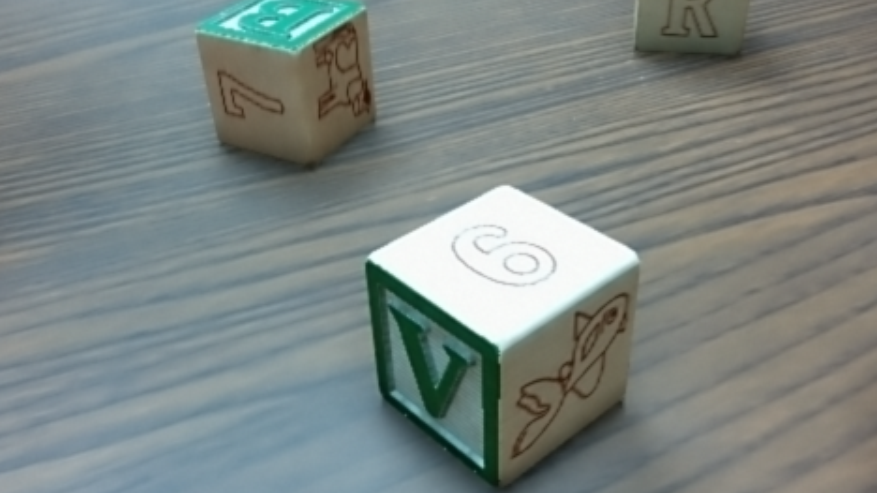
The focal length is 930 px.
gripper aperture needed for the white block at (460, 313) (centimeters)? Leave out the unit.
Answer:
4.5
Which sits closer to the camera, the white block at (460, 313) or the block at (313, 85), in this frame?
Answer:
white block
